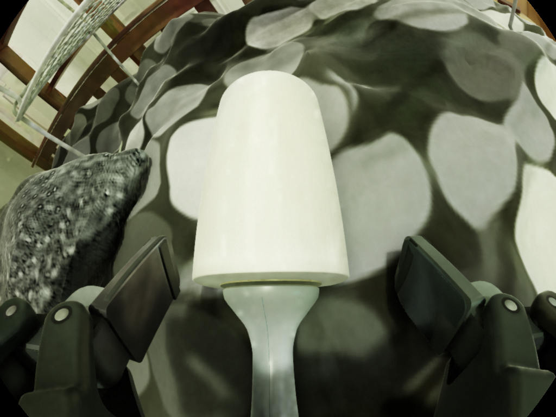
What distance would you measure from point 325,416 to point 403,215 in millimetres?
106

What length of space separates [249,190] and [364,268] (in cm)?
6.3

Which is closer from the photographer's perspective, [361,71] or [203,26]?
[361,71]

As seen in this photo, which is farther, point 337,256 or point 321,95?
point 321,95

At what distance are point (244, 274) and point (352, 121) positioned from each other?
10.5cm

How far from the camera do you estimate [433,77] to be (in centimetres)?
11.7

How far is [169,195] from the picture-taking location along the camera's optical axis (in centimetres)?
15.5

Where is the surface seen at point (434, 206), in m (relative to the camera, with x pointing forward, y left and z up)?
(0.086, -0.072, 0.001)

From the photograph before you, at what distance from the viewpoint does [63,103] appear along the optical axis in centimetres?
40.0

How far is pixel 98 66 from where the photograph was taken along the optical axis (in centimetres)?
37.2

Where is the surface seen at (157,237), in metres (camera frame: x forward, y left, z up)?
(0.066, 0.040, -0.009)

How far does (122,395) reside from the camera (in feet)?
0.097

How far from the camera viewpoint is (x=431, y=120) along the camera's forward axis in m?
0.102

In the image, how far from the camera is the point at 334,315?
91 millimetres

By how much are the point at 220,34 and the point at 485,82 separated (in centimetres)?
30.2

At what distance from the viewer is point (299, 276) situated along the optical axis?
0.065 metres

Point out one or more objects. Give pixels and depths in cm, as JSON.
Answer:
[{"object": "white lint roller", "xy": [284, 212], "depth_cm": 6.6}]
